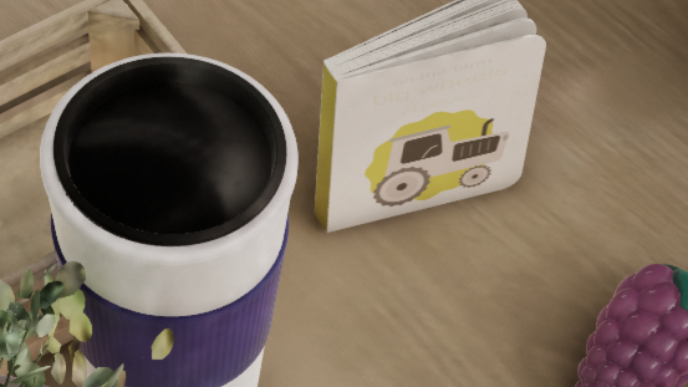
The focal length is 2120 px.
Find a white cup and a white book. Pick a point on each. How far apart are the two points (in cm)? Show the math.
White cup: at (215, 362), depth ~ 77.2 cm
White book: at (453, 107), depth ~ 86.2 cm
Gap across the image ~ 13.8 cm
Depth gap = 86.2 - 77.2 = 9.0 cm
Distance = sqrt(gap across the image**2 + depth gap**2) = sqrt(13.8**2 + 9.0**2) = 16.5 cm
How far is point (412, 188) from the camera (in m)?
0.900
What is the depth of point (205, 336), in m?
0.752
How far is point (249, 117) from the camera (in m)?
0.748
